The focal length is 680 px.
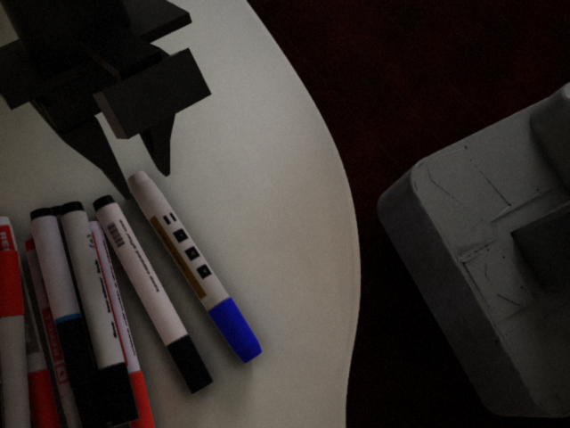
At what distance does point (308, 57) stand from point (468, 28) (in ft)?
1.350

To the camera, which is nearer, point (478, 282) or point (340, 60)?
point (478, 282)

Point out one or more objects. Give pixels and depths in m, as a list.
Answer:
- black capped white marker (122, 236): 0.432 m
- blue capped marker (166, 233): 0.438 m

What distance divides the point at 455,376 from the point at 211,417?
104.8 cm

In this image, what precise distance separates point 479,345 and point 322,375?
2.758ft

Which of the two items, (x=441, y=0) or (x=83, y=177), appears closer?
(x=83, y=177)

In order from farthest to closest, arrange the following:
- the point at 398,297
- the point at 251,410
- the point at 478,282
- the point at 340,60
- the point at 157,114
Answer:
the point at 340,60
the point at 398,297
the point at 478,282
the point at 251,410
the point at 157,114

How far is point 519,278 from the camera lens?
3.879ft

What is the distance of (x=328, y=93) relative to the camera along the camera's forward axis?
1.495 m

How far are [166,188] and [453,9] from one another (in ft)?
4.401

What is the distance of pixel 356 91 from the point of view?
1.510 m

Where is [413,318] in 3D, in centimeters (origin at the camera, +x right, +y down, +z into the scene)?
(26.5, 21.6, 139.4)

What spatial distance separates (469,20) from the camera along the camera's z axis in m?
1.621

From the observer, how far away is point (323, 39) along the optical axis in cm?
152.9

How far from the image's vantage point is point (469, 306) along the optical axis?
3.885 feet

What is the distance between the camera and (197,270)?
1.425 ft

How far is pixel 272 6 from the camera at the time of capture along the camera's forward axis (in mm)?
1526

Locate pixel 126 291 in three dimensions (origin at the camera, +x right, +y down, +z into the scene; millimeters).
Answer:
(-103, 50, 440)
